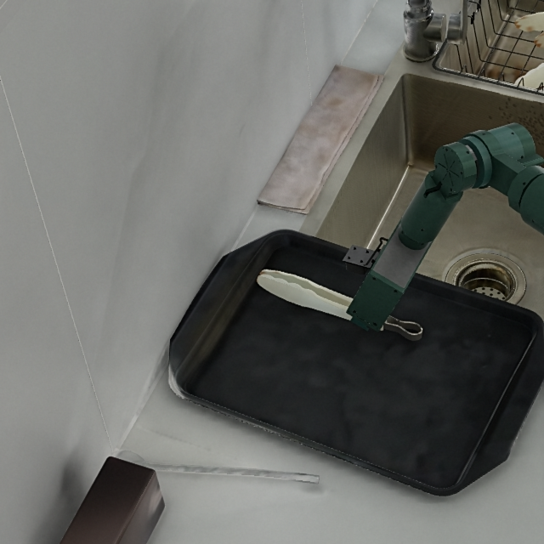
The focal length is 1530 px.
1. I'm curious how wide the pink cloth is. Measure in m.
0.07 m
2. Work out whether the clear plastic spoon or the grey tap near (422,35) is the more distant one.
The grey tap
